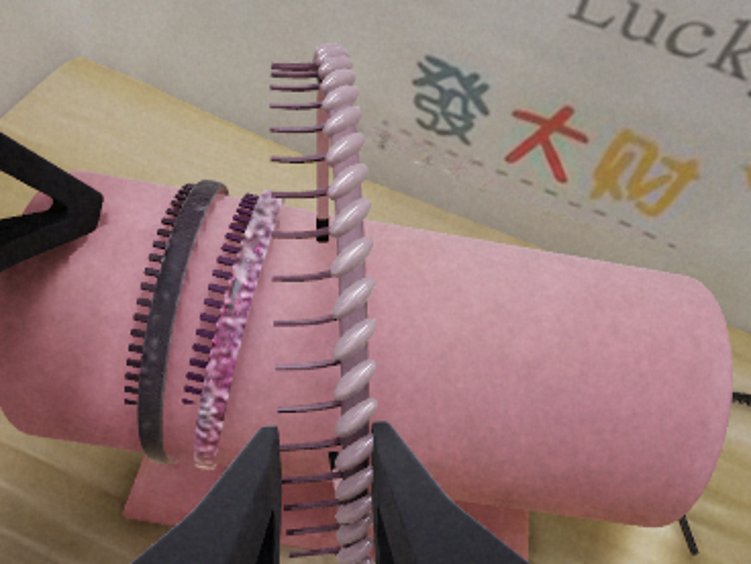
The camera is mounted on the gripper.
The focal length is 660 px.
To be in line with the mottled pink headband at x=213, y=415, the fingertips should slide 1.7in to the left.
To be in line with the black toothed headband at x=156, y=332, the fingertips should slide 2.4in to the left.
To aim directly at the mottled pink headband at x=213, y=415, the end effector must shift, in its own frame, down.
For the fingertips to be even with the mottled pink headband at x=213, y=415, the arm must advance 3.9in.
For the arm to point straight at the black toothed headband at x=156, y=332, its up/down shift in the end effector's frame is 1.6in down.
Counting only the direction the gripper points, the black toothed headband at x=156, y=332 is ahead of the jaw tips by 4.3in.
